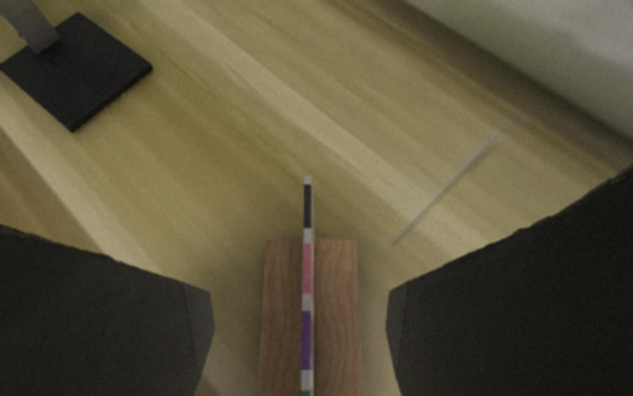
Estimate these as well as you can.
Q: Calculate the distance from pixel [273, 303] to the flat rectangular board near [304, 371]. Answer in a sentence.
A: My estimate is 72 mm.
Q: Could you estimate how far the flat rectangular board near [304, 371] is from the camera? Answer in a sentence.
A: The camera is 125 mm from the flat rectangular board near [304, 371].
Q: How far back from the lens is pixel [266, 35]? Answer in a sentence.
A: The depth is 307 mm.
